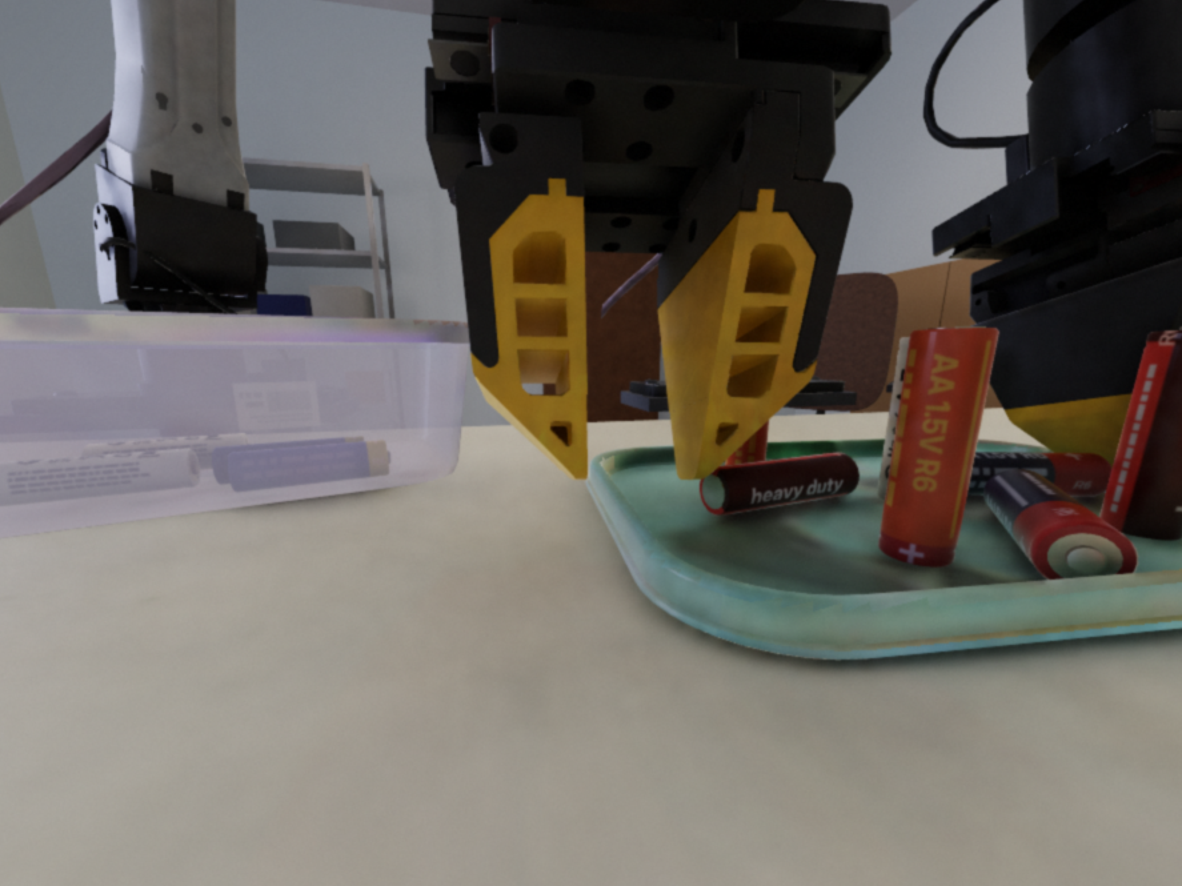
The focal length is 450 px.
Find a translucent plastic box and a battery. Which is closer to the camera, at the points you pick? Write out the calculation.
Translucent plastic box: pixel (221, 425), depth ≈ 12.9 cm
Battery: pixel (952, 433), depth ≈ 8.7 cm
Compare the depths: 8.7 < 12.9
Closer to the camera: battery
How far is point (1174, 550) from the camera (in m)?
0.10
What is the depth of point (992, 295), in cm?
16.6
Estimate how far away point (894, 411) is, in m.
0.13
